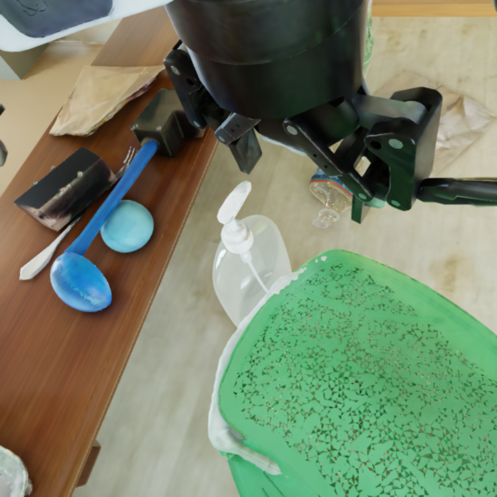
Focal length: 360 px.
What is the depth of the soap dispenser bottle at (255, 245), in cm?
38.3
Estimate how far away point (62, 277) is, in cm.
37.5
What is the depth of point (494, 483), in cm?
22.1
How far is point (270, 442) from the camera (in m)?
0.247
